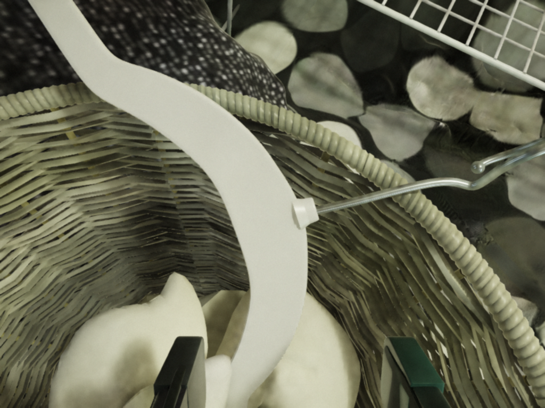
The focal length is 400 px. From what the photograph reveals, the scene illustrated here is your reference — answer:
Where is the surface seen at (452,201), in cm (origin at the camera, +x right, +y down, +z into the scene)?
(21.0, -0.3, 47.1)

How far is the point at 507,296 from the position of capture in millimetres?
125

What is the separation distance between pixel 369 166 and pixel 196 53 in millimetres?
275

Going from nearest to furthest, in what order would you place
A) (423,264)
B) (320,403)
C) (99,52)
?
(99,52), (423,264), (320,403)

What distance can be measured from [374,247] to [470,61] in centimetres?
46.6

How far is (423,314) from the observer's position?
0.157 metres

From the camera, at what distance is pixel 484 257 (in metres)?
0.459

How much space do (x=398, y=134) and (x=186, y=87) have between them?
1.348 feet

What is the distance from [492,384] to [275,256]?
0.270ft

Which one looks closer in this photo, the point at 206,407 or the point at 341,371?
the point at 206,407

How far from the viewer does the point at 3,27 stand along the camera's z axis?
303 millimetres

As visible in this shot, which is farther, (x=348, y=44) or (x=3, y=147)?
(x=348, y=44)

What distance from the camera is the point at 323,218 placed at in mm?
181

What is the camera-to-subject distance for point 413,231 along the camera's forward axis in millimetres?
146

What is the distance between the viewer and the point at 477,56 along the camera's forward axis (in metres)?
0.349

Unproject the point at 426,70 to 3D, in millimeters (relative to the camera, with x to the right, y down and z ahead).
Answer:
(205, -178, 537)

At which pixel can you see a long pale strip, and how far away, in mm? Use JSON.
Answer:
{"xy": [277, 210], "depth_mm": 137}

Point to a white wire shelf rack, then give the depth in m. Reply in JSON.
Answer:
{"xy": [436, 34], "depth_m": 0.351}

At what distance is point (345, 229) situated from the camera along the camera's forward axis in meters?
0.175
